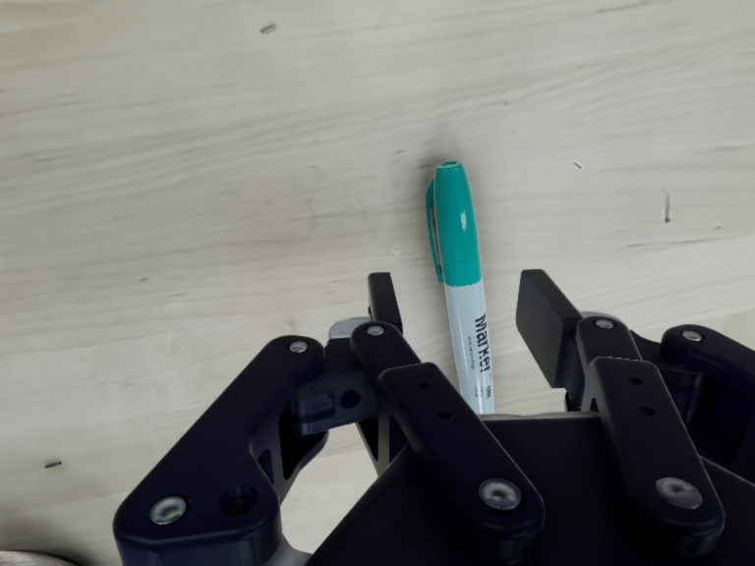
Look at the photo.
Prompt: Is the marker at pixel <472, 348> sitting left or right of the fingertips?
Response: right

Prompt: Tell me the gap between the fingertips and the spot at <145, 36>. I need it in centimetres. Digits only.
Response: 14.7

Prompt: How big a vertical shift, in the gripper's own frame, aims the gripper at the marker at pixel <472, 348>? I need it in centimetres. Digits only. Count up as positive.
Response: -4.6

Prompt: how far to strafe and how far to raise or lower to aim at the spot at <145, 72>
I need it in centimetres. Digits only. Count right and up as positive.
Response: [-11.1, 6.7]

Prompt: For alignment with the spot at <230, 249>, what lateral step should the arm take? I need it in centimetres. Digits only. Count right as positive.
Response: -8.7

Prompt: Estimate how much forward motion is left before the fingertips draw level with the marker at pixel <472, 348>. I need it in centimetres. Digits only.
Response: 3.9

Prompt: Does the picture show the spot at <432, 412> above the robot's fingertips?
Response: no

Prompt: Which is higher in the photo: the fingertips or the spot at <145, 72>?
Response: the spot at <145, 72>

